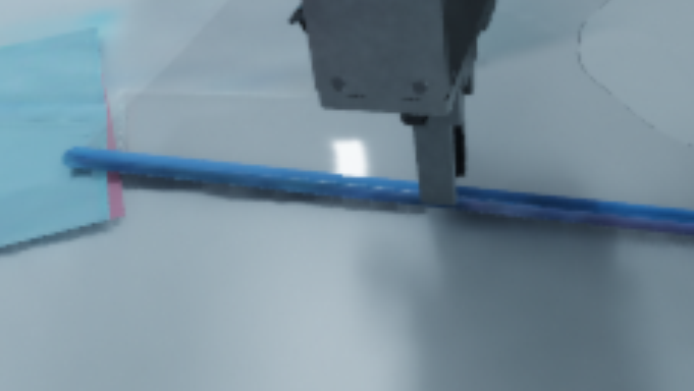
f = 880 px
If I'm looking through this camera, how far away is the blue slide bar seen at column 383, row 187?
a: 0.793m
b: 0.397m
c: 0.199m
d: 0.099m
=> b: 0.397m
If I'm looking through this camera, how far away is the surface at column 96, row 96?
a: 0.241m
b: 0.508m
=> b: 0.508m
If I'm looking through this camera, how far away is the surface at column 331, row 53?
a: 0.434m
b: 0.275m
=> b: 0.275m
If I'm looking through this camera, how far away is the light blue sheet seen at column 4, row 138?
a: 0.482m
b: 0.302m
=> a: 0.482m
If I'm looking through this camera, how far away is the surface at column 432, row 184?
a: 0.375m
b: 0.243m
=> a: 0.375m
